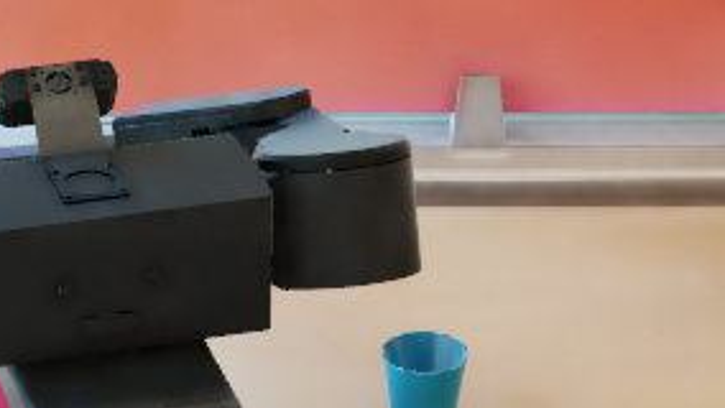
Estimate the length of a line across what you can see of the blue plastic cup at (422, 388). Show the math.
True size: about 6.7 cm
Edge pixels: (388, 388), (462, 388)
Apparent size = 462 - 388 = 74 px
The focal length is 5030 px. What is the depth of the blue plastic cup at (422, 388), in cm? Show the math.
Depth = focal length * true size / apparent size = 5030 * 6.7 / 74 = 455.4 cm
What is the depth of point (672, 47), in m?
4.96
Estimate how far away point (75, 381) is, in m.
3.79
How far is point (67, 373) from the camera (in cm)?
379.6
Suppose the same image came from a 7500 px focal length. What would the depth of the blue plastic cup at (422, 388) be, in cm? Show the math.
Depth = focal length * true size / apparent size = 7500 * 6.7 / 74 = 679.1 cm
